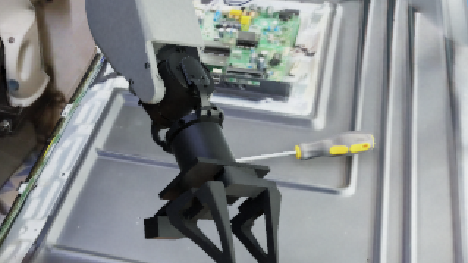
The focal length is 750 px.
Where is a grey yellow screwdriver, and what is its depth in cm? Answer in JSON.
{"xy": [327, 146], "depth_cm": 100.6}
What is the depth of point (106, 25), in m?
0.837
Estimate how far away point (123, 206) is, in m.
0.964
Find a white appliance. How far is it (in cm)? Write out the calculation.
Pixel: (11, 24)
Endpoints: (4, 46), (37, 40)
Span in pixels = sqrt((37 - 4)**2 + (46 - 40)**2) = 34 px
Actual span ~ 11.5 cm
Distance from the camera = focal length * actual span / span in pixels = 750 * 11.5 / 34 = 253.7 cm
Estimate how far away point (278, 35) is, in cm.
124.1
